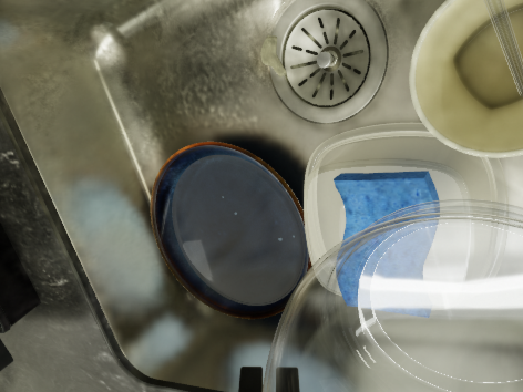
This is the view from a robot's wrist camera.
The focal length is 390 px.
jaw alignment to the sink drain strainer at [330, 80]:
Right 0.057 m, up 0.066 m.
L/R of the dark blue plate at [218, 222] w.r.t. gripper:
Left.
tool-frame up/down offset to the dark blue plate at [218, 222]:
Down 0.093 m.
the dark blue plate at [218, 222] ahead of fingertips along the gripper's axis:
0.319 m.
